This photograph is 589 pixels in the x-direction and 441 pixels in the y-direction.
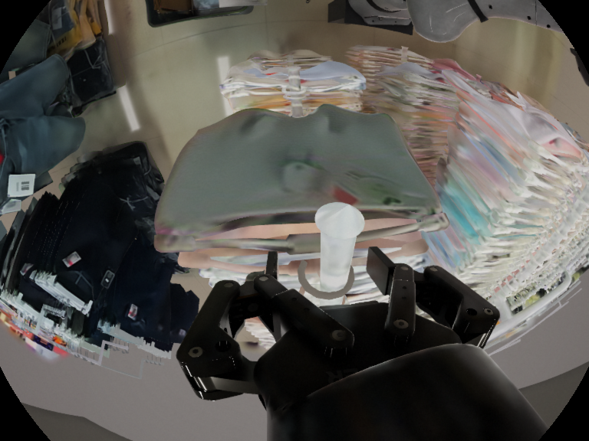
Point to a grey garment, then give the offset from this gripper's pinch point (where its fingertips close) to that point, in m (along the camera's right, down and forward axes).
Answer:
(241, 186), offset (-0.079, -0.065, 0.063)

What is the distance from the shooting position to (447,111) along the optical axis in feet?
1.524

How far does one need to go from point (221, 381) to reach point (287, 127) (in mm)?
326

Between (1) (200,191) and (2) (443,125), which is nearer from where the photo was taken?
(1) (200,191)

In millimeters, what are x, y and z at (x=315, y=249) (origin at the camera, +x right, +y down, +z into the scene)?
(17, 24, 183)

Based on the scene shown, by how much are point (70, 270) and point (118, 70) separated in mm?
1162

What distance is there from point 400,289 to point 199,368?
3.54 inches

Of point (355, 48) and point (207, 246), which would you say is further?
point (355, 48)

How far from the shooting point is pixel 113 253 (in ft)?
3.031

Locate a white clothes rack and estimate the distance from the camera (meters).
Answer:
[333,266], 0.130 meters

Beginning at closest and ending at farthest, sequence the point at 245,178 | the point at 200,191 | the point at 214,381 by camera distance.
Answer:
the point at 214,381 < the point at 200,191 < the point at 245,178

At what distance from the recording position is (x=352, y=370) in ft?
0.199

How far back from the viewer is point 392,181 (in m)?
0.244

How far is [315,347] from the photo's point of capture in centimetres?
7.3

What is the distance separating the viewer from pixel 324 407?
1.34 inches

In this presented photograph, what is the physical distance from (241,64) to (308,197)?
43.9 centimetres

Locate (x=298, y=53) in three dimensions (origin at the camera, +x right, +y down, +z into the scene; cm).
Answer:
(1.4, -57.5, 63.0)

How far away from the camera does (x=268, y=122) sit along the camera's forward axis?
1.050 ft

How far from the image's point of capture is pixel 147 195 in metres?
1.477

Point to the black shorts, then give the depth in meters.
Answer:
(97, 260), 0.796 meters
